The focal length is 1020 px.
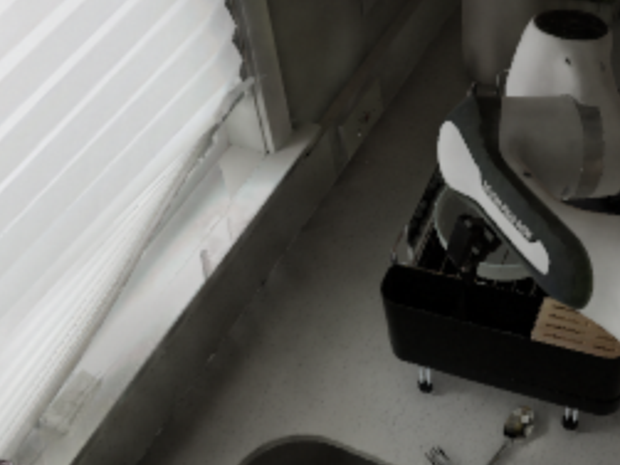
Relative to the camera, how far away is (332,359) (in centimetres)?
144.1

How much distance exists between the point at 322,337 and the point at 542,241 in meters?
0.712

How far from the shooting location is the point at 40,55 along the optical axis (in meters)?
1.028

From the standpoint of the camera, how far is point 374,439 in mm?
1349

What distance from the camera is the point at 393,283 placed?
131.2 centimetres

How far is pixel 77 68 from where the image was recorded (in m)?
1.084

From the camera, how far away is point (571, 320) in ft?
3.940

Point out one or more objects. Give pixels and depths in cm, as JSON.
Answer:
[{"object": "utensil holder", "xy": [413, 325], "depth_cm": 127.0}]

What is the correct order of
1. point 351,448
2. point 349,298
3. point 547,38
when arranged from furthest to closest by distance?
point 349,298 → point 351,448 → point 547,38

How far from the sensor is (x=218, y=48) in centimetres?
128.8

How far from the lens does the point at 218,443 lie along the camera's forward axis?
1.377m

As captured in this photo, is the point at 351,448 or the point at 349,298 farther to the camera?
the point at 349,298

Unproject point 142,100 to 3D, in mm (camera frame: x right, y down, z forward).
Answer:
(-198, -155, 1198)

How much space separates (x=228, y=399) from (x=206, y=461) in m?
0.097

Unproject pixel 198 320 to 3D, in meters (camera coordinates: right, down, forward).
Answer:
(-0.154, 0.122, 1.415)

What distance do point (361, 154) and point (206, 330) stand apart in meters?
0.442

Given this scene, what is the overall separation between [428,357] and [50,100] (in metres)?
0.577
